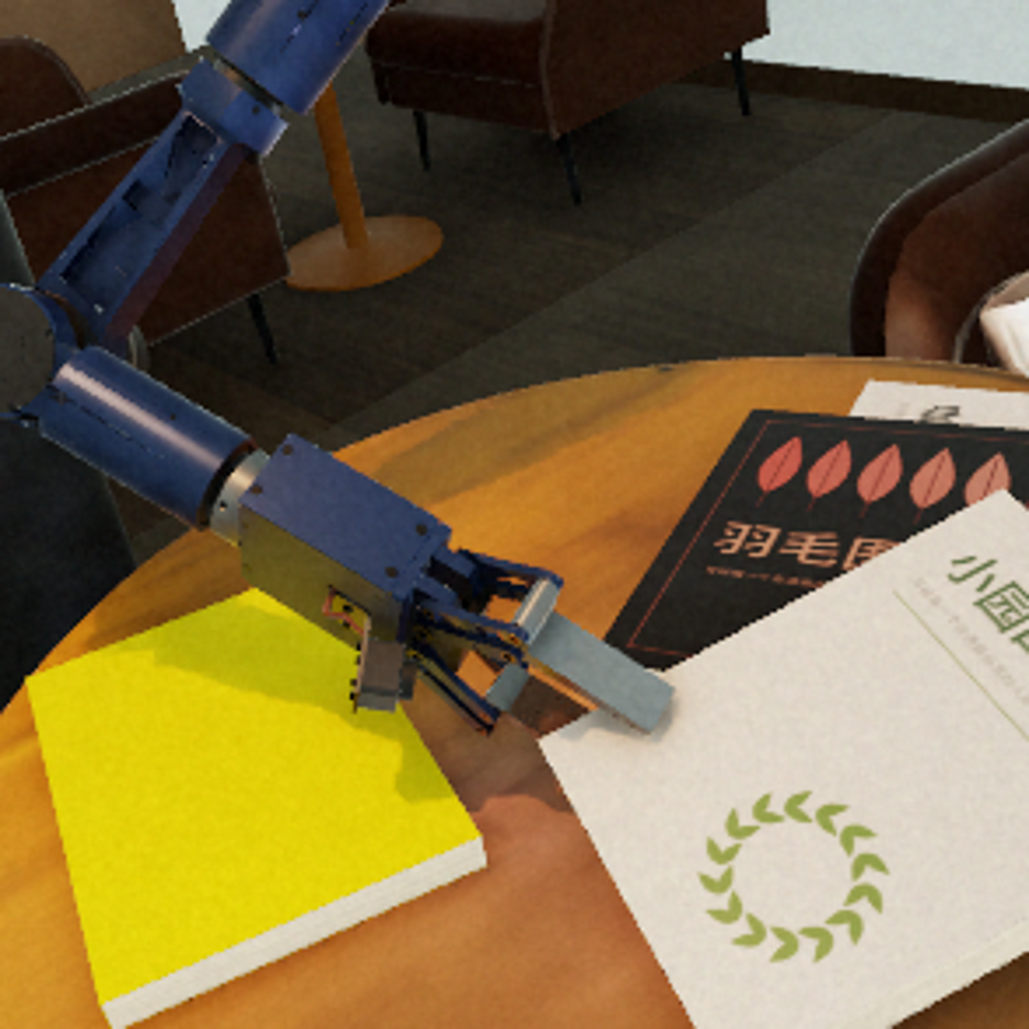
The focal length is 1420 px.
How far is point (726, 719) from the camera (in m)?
0.55
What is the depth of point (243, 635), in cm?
74.2
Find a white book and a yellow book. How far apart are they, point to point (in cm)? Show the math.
White book: pixel (834, 729), depth: about 53.1 cm
Yellow book: pixel (187, 880), depth: about 59.9 cm
Gap across the image: about 26.3 cm
Depth gap = 59.9 - 53.1 = 6.8 cm
Distance = sqrt(gap across the image^2 + depth gap^2) = sqrt(26.3^2 + 6.8^2) = 27.2 cm
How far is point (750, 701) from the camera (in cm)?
55.1
